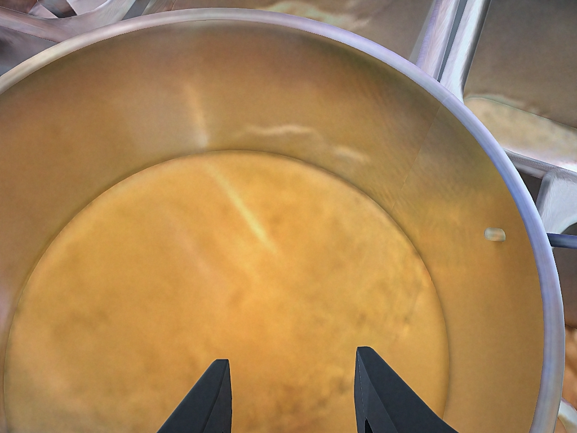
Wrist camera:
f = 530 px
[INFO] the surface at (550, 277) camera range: 163 mm.
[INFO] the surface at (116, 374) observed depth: 229 mm.
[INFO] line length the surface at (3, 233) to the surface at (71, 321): 49 mm.
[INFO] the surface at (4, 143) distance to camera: 202 mm.
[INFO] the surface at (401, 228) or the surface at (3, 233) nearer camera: The surface at (3, 233).
